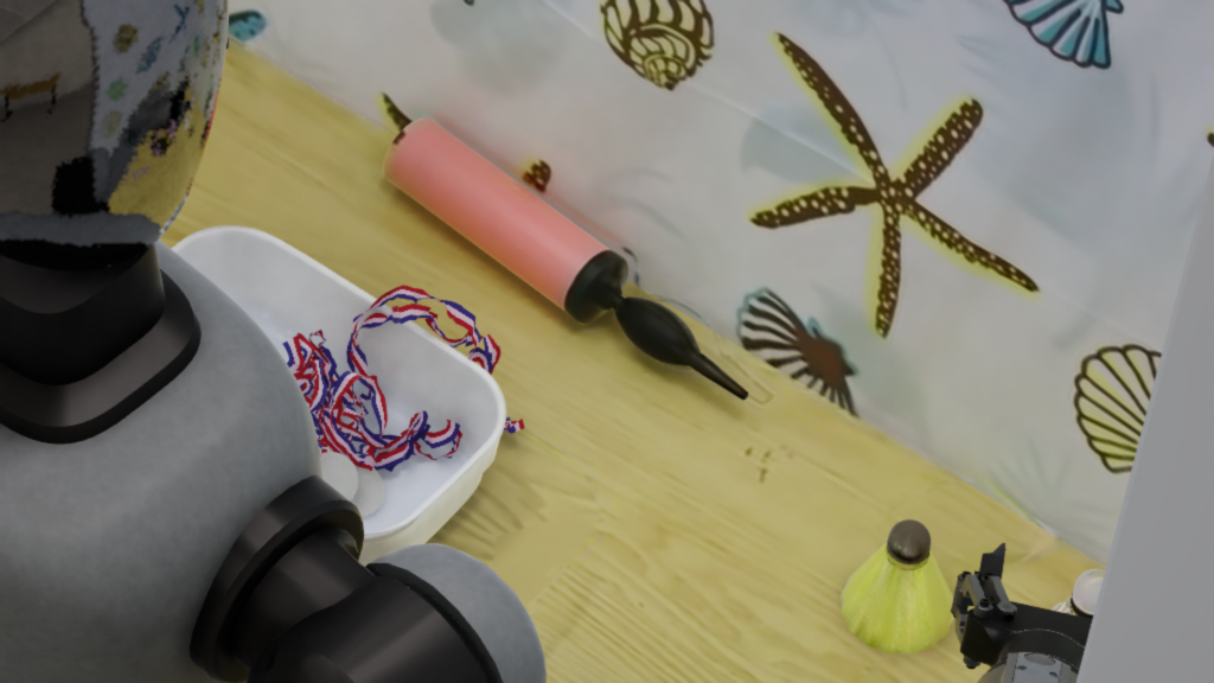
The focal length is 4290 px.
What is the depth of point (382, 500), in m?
2.661
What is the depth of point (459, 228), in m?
2.779
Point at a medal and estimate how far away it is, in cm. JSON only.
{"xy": [397, 442], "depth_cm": 266.4}
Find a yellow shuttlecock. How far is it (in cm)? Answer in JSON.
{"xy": [912, 582], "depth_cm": 259.3}
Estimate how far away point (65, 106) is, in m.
1.756
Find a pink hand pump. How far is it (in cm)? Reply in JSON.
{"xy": [574, 278], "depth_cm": 273.2}
